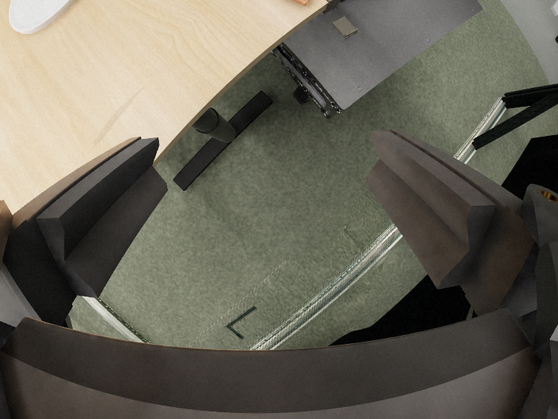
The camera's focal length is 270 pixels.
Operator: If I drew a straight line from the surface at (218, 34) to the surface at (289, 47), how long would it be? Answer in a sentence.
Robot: I get 0.283 metres.
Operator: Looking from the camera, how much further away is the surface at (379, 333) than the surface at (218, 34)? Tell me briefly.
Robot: By about 0.747 metres.
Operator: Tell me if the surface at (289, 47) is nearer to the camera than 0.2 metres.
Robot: No
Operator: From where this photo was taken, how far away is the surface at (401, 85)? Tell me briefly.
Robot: 0.889 metres or so.
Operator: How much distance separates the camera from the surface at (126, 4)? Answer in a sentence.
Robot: The depth is 0.222 metres.
